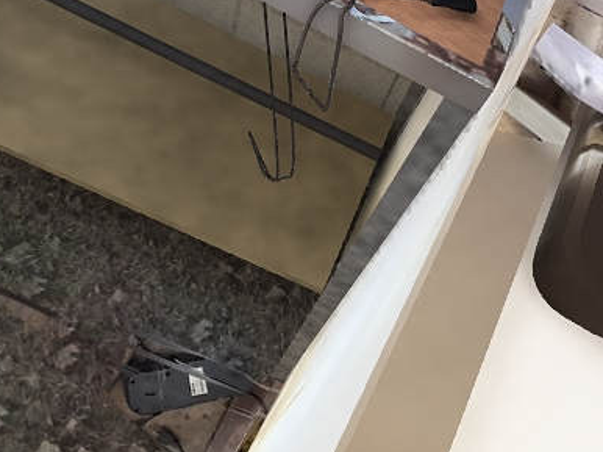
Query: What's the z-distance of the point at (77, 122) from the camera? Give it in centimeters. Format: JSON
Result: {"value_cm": 126.0}
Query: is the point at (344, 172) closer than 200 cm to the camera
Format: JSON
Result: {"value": true}
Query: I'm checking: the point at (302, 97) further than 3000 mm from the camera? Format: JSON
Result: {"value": false}
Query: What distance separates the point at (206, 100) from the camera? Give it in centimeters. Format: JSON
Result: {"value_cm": 135.0}
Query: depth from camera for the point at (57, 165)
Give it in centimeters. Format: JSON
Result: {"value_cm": 120.8}
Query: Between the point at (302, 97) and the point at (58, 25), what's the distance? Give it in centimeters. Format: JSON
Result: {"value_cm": 49.7}
